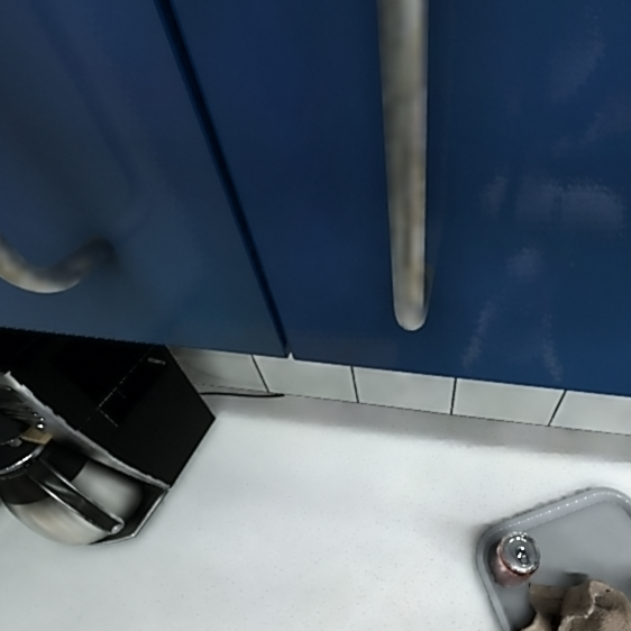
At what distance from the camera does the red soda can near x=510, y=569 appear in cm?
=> 43.5
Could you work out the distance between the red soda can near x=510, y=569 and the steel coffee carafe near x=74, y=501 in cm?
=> 60.3
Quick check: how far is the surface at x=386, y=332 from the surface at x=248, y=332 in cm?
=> 5.6
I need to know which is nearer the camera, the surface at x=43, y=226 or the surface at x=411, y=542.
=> surface at x=43, y=226
